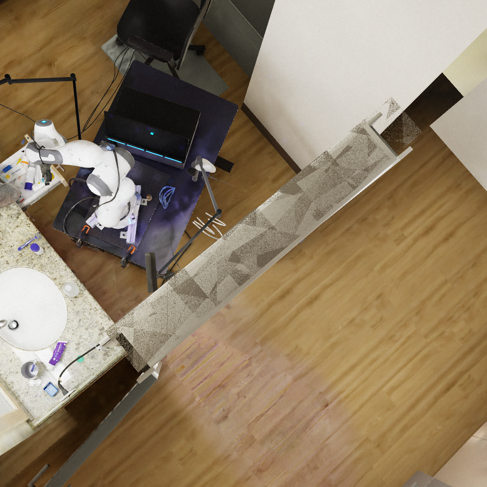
i wonder if the black electronic equipment at column 141, row 126 is wider than 0.2 metres
Return a boolean. -> true
How long do you think the black electronic equipment at column 141, row 126 is? -> 0.42 metres
Is the black electronic equipment at column 141, row 126 farther from the camera than the office chair, or is it the other way around? -> the office chair
